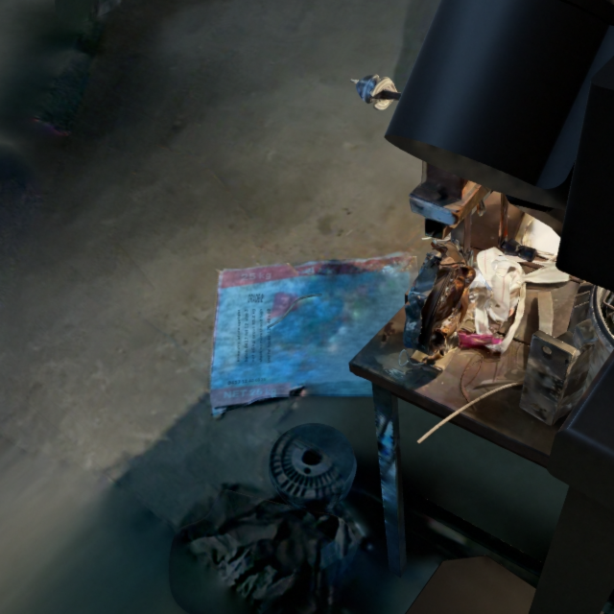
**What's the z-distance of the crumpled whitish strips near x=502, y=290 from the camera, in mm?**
994

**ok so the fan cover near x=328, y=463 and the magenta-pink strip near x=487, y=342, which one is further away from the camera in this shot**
fan cover

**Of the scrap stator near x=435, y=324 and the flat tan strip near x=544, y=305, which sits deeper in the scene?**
flat tan strip

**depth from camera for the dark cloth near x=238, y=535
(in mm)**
1616

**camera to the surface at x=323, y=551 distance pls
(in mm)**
1555

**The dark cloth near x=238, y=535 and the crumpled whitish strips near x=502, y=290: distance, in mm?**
967

